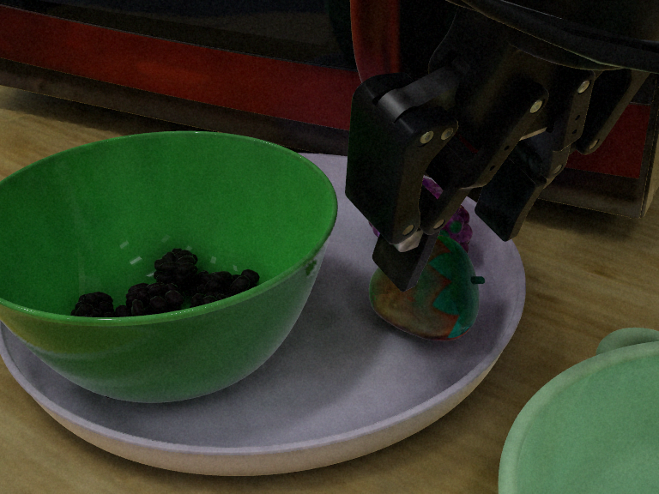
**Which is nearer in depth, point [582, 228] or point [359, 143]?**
point [359, 143]

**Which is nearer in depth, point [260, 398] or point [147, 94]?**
point [260, 398]

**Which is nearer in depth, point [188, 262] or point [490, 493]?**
point [490, 493]

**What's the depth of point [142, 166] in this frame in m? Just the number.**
0.465

